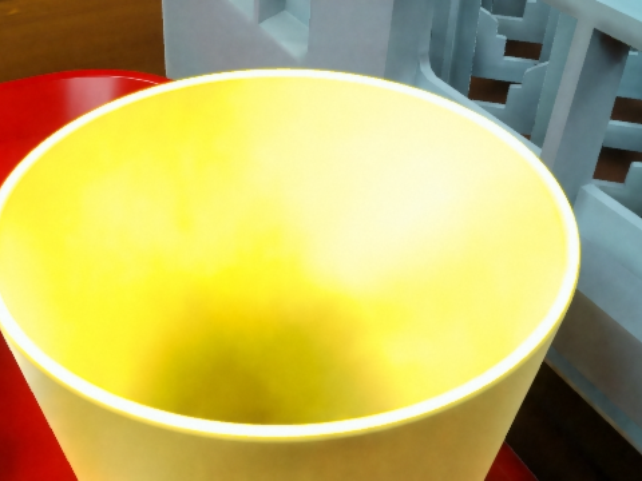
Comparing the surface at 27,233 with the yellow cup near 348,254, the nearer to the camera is the surface at 27,233.
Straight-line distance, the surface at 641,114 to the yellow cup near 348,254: 19.9 cm.
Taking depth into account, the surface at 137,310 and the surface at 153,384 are 1.8 cm apart.
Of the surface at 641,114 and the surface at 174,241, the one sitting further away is the surface at 641,114.
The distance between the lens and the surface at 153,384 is 15.2 cm.
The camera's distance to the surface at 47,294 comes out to 11.5 cm.
